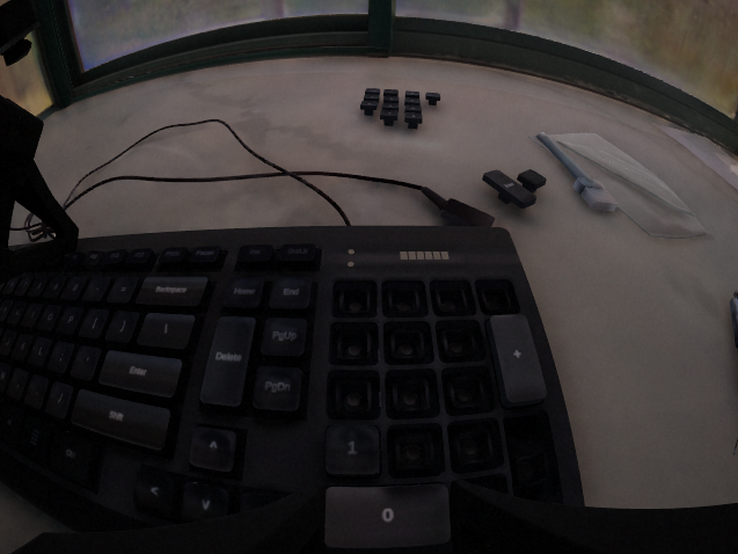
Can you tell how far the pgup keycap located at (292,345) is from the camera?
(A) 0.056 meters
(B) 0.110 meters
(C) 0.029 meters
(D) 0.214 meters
(B)

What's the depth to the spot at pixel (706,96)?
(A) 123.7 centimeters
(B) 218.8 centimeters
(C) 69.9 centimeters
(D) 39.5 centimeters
(D)

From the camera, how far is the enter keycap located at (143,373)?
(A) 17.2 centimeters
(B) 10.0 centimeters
(B)

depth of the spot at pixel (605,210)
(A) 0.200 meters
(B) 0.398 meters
(A)

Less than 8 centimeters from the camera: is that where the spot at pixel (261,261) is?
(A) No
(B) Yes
(A)

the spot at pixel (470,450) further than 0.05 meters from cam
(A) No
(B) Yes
(B)

